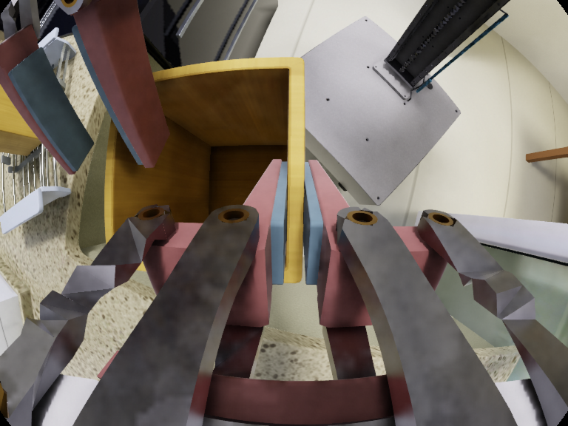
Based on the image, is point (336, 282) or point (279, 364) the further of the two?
point (279, 364)

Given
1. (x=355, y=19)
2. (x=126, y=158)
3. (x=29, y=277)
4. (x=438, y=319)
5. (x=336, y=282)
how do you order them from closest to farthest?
1. (x=438, y=319)
2. (x=336, y=282)
3. (x=126, y=158)
4. (x=29, y=277)
5. (x=355, y=19)

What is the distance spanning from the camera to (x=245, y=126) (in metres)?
0.153

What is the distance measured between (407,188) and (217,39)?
1.090 meters

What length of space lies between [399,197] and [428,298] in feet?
4.068

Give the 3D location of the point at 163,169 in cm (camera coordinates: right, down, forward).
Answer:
(-7.2, -2.6, 12.8)

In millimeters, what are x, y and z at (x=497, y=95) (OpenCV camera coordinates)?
(1530, -840, 1072)

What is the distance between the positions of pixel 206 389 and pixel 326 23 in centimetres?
157.1

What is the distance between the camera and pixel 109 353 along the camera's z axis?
318 millimetres

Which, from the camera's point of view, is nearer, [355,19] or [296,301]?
[296,301]

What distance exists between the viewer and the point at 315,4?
1070 mm

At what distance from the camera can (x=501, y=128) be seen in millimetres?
1084

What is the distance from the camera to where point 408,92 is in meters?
0.703

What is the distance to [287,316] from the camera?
1.436ft

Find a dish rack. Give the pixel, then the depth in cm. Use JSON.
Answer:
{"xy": [18, 218], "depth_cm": 22.5}

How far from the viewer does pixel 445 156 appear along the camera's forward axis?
110.4 cm

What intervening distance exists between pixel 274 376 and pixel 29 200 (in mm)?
485

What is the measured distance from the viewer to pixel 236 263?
0.102 feet
